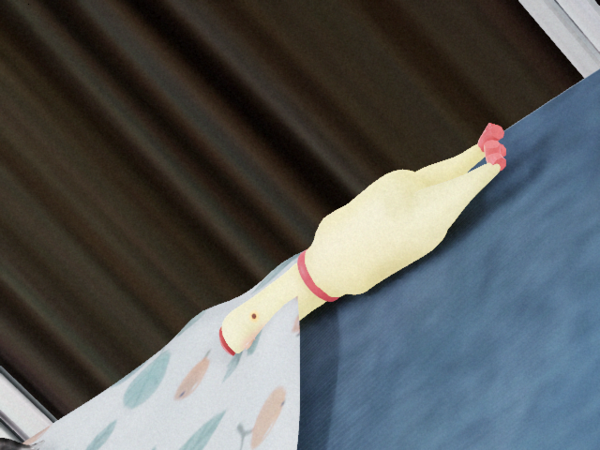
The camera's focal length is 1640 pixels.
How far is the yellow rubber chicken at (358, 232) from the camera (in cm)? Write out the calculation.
Physical size ≈ 3.3 cm
Endpoints: (342, 207), (388, 276)
Size in pixels = sqrt((388 - 342)^2 + (276 - 207)^2) = 83 px
Depth = focal length * physical size / size in pixels = 1640 * 3.3 / 83 = 65.2 cm
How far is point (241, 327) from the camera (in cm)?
66.8
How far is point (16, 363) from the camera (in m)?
1.059
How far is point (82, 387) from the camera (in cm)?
106.5
